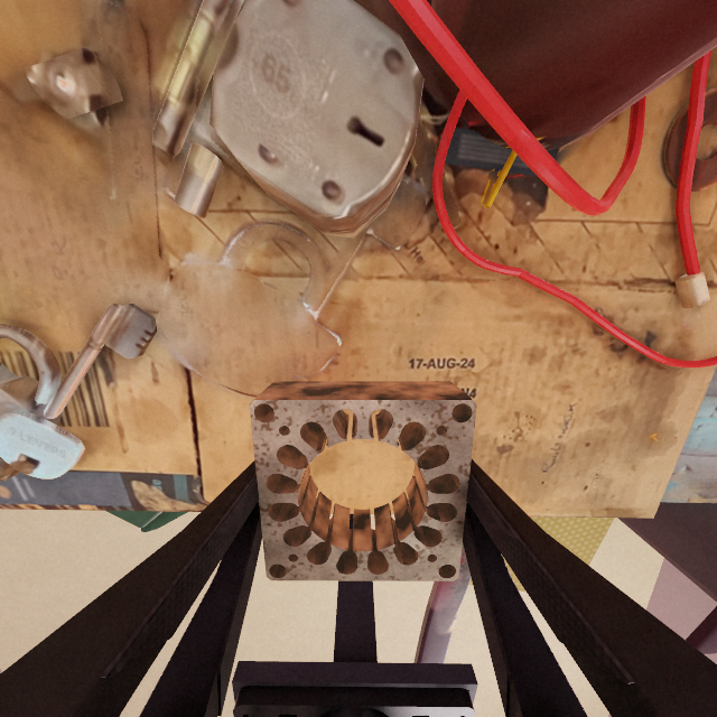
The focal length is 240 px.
Q: the depth at the silver padlock seen at 294,81 in centimeters?
A: 8.7
Q: Say the depth of the small metal fitting seen at 61,87. Measure in centimeters.
A: 10.4
Q: The silver padlock seen at 294,81 to the small metal fitting seen at 61,87, how far in centimeters?
A: 10.7
Q: Distance of point 203,515 from the lens in centimeters?
A: 6.5
